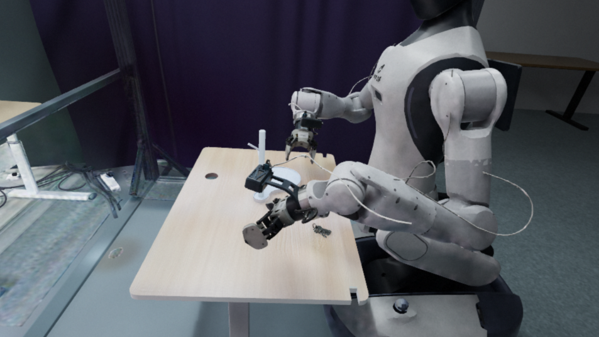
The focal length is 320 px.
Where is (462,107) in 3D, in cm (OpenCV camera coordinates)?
(33.6, -12.5, 65.8)

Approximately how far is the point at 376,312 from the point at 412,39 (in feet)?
2.833

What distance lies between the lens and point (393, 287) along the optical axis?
4.163ft

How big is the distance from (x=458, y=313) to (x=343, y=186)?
822 millimetres

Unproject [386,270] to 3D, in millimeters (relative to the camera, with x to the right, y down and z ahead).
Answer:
(365, 429, 1343)

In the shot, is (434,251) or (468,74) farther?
(434,251)

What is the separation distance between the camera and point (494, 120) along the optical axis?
676mm

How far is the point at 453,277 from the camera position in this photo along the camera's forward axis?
111.9 cm

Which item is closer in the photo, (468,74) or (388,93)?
(468,74)

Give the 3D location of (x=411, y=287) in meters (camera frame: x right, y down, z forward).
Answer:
(0.438, 0.464, 1.253)

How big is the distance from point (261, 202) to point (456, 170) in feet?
2.104

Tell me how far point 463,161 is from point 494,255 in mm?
1516

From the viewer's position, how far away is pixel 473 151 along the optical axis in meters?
0.679

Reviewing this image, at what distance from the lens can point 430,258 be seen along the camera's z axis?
105.8 centimetres

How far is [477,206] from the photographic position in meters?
0.692

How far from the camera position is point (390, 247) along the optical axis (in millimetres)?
1016

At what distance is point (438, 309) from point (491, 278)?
22.7 cm

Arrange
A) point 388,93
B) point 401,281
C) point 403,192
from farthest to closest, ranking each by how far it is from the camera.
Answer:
1. point 401,281
2. point 388,93
3. point 403,192

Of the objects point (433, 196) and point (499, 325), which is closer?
point (433, 196)

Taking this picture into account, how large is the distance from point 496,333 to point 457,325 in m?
0.135

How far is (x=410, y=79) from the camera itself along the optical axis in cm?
79.9

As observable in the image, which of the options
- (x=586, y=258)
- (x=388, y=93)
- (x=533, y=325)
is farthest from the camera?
(x=586, y=258)

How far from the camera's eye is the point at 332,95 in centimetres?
122.6
